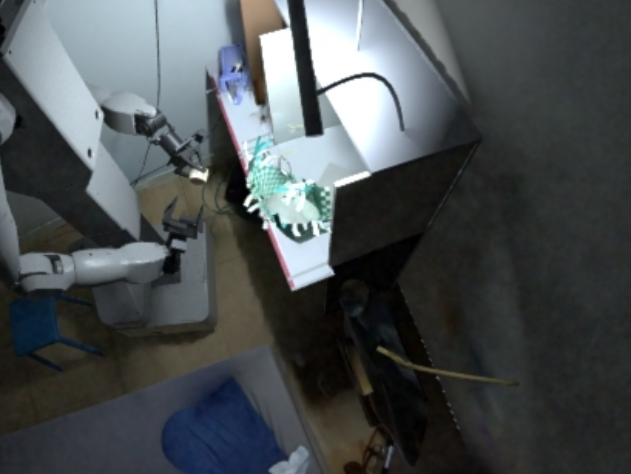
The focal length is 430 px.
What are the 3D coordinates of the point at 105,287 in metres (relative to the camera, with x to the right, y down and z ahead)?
(-0.903, 0.200, 1.686)

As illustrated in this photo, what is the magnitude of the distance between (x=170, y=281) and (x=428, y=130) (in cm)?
136.8

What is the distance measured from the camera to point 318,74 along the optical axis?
996mm

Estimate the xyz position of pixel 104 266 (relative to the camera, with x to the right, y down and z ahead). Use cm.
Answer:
(-57.3, 6.9, 106.6)

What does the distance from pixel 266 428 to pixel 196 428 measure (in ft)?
0.966

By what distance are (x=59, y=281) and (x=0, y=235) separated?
10.33 inches

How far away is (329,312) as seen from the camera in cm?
205.5

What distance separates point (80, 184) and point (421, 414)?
1.343m

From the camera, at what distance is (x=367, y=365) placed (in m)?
1.567

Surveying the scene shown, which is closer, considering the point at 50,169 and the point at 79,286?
the point at 50,169

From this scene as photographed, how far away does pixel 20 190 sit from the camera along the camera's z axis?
94.3 centimetres

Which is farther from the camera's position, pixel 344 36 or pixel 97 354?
pixel 97 354

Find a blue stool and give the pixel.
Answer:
(30, 321)

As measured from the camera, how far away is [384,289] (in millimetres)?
2091

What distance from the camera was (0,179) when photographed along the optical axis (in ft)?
2.290

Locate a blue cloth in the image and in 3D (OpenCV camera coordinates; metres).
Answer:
(210, 445), at (-0.450, 0.853, 1.602)

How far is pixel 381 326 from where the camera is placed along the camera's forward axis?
139.2 centimetres

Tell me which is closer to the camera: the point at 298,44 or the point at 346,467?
the point at 298,44

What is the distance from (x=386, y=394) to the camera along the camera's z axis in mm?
1545
